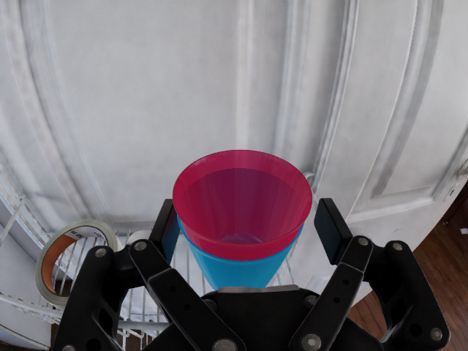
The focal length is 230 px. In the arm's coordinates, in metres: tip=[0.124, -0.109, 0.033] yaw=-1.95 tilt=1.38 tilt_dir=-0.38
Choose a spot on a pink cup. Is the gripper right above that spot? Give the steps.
Pink cup: pixel (264, 212)
Where the gripper would land: (245, 249)
Error right in the picture ≈ 0.014 m
Error up in the picture ≈ 0.013 m
Picture right, in the arm's axes = (cos(yaw), sin(yaw)) = (cos(-1.95), sin(-1.95)) = (-0.370, -0.929)
Picture up, in the arm's axes = (-sin(yaw), cos(yaw)) = (0.929, -0.370)
Move = error right × picture right + error up × picture up = 0.014 × (-0.370, -0.929) + 0.013 × (0.929, -0.370) = (0.007, -0.018) m
New position = tip + move = (0.124, -0.109) + (0.007, -0.018) = (0.131, -0.127) m
Distance to move = √(0.007² + (-0.018)²) = 0.019 m
Lined up (within 0.02 m)? 0.019 < 0.02, so yes
